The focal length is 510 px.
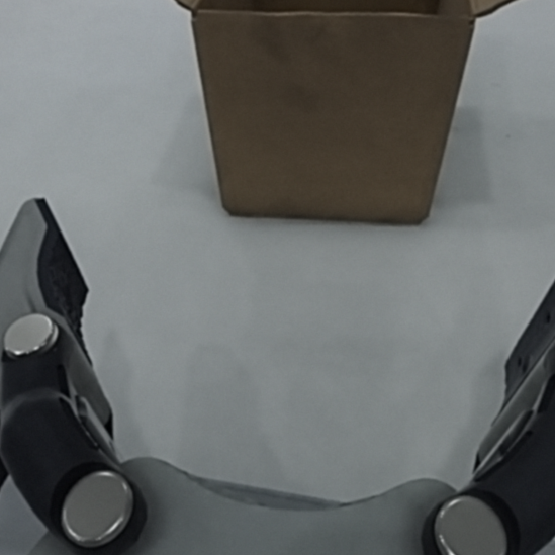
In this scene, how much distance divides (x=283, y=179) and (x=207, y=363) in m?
0.07

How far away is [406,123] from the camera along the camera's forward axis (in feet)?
0.52

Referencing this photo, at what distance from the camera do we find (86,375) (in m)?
0.10

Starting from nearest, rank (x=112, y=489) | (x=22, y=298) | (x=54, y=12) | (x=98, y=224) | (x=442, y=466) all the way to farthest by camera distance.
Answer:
(x=112, y=489), (x=22, y=298), (x=442, y=466), (x=98, y=224), (x=54, y=12)

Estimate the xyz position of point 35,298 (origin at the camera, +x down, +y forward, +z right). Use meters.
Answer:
(0.004, 0.098, -0.045)

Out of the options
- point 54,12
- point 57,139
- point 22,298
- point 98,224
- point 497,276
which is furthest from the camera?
point 54,12

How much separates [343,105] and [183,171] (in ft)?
0.29

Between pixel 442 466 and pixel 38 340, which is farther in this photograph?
pixel 442 466

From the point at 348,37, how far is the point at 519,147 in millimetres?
120

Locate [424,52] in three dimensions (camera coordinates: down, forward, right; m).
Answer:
(-0.064, 0.140, 0.042)

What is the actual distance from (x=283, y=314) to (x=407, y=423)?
5.2 cm

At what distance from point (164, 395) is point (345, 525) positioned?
0.10 meters

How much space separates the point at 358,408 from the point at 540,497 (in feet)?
0.31

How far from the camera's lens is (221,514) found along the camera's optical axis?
67mm

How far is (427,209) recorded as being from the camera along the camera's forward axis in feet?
0.62

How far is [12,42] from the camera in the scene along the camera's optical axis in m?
0.29

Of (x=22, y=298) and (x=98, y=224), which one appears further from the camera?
(x=98, y=224)

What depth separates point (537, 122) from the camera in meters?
0.23

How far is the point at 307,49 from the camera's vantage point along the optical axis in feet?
0.47

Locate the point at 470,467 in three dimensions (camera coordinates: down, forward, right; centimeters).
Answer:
(5.2, 14.2, 5.3)

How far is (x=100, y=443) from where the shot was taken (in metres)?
0.08

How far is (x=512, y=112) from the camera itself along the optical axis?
0.24 meters

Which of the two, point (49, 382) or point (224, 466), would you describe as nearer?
point (49, 382)
